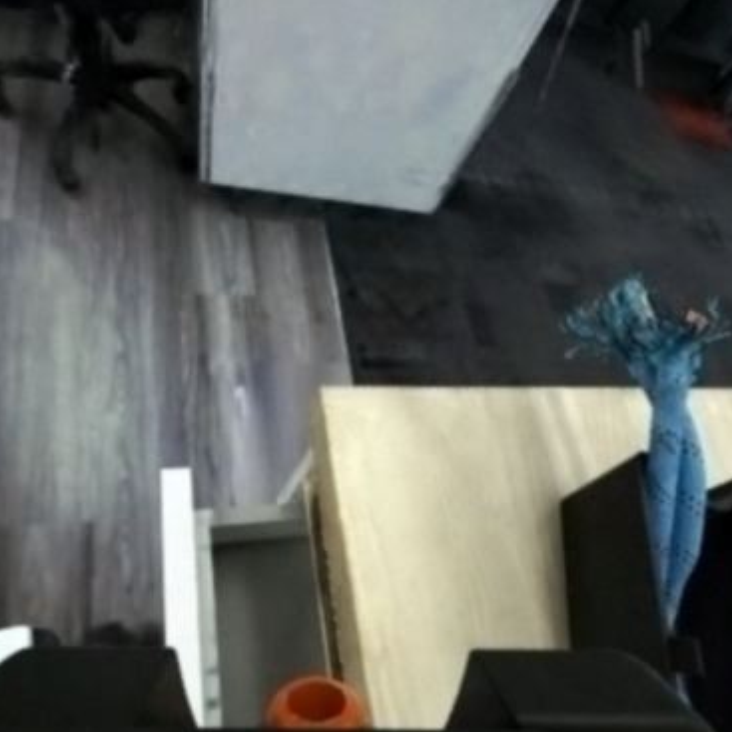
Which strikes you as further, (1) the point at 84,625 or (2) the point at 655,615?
(1) the point at 84,625

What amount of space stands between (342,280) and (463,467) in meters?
1.31

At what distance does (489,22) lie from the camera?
1321 millimetres

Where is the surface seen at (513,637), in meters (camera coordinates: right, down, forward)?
(0.080, 0.152, 0.209)

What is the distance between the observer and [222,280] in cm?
135.1

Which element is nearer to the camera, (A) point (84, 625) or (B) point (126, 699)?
(B) point (126, 699)

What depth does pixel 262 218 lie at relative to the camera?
155.2 centimetres

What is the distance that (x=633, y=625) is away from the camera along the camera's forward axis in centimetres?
18.9

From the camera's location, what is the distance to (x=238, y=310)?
1.31 metres

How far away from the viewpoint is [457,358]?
1.54m

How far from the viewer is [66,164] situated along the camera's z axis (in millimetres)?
1253

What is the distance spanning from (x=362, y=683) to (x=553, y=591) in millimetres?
127

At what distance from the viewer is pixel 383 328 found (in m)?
1.49

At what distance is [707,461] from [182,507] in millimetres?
380

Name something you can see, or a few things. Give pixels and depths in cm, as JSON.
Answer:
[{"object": "blue rope", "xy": [671, 395], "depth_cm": 22.2}]

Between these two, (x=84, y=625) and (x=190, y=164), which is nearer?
(x=84, y=625)

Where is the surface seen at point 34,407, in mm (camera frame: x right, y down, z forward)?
(-823, 116, 931)

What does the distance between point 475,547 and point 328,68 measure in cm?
134.3
